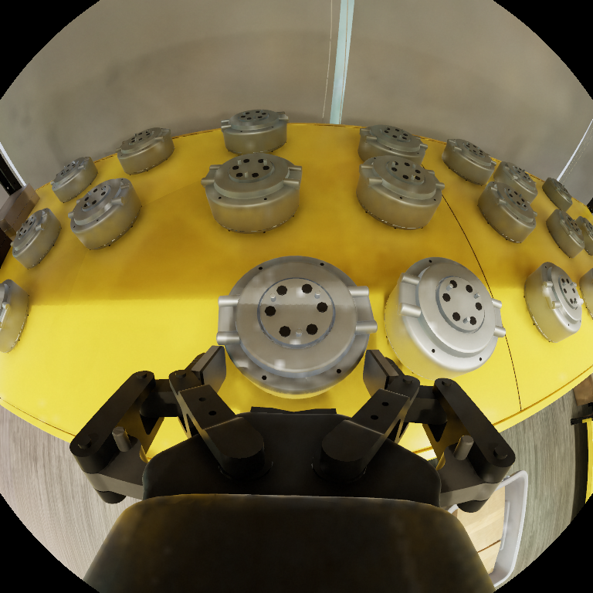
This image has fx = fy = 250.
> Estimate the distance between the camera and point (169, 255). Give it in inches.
8.5
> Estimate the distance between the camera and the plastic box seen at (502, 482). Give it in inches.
18.0
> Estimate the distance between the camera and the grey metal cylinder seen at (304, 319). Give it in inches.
5.4
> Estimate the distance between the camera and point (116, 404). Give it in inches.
2.7
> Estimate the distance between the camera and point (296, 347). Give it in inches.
5.3
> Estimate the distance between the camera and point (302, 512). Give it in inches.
0.8
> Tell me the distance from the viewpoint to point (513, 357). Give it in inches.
6.7
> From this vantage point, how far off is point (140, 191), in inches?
10.6
